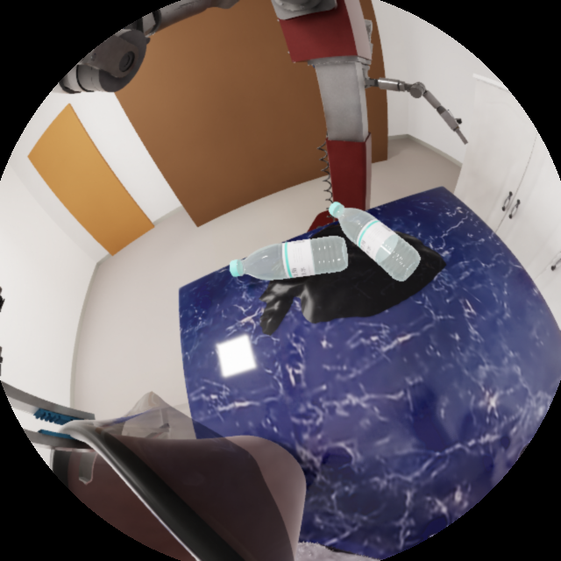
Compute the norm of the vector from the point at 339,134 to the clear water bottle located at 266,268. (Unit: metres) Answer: It's about 0.525 m.
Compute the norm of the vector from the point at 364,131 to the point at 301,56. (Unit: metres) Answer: Roughly 0.308 m in a straight line.
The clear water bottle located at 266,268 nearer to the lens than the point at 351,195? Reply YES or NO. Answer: YES
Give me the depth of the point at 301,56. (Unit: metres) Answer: I'd estimate 0.293 m.
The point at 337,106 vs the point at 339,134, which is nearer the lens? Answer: The point at 337,106.
